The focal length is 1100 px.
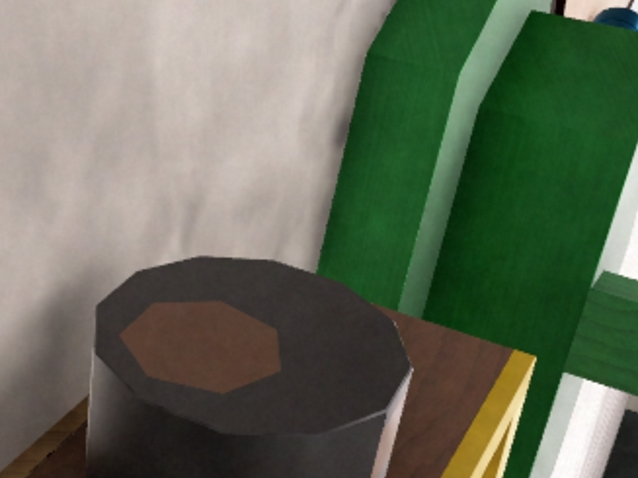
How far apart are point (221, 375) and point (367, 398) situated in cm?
2.0

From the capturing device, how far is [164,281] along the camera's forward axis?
0.170 metres

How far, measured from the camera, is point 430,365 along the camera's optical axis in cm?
21.0

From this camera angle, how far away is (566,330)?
0.980 feet

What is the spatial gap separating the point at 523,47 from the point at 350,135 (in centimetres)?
6.3

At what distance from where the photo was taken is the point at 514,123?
0.965 feet

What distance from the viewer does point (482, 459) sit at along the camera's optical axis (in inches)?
7.40

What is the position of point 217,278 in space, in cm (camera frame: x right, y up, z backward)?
(-1.6, -0.6, -17.4)

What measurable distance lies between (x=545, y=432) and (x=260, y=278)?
15.7 cm

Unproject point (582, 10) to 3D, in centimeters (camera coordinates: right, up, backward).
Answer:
(12.0, 10.5, -53.7)

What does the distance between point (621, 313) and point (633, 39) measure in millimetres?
74

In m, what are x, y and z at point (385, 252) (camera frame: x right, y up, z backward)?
(0.016, -0.004, -0.280)

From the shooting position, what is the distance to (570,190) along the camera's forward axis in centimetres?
29.2

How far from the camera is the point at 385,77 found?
27.3cm

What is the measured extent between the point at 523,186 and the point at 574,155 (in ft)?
0.048

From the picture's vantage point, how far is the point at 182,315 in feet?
0.534

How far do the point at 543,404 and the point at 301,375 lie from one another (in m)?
0.165

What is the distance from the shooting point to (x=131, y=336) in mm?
156
